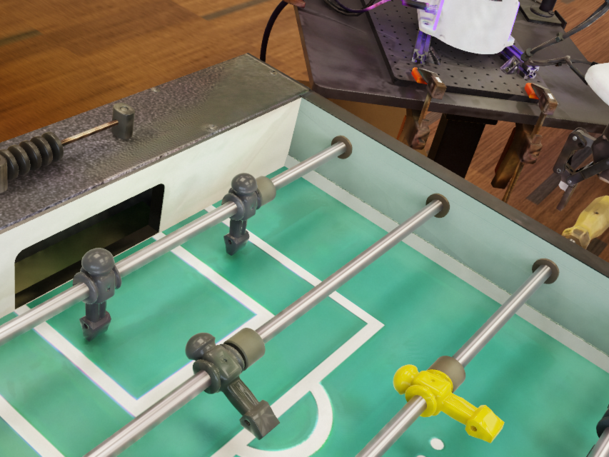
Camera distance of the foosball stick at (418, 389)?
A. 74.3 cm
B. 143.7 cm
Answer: A
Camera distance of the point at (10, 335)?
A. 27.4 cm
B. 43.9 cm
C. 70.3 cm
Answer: C
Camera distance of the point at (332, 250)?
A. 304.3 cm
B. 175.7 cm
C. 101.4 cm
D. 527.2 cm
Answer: C
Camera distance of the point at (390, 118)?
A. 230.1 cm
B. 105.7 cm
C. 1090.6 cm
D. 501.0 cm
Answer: A
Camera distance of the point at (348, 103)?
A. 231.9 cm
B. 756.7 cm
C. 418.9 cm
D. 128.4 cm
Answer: A
